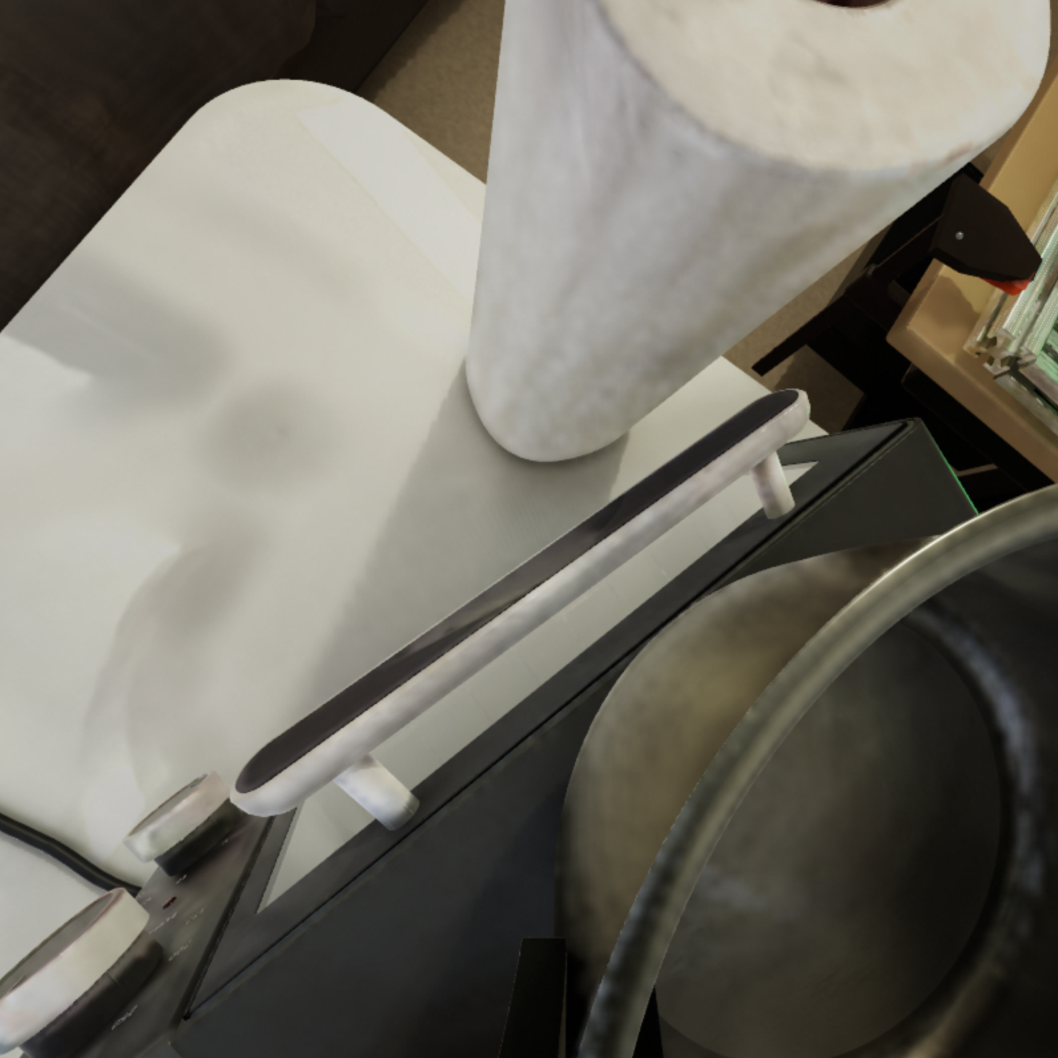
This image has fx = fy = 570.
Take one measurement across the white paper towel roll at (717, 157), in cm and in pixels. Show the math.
True size ≈ 12.2 cm
Edge pixels: (490, 157), (975, 157)
Size in the image = 975 − 490 = 485 px
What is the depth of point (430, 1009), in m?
0.150
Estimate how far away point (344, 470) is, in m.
0.343
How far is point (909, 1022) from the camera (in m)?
0.143
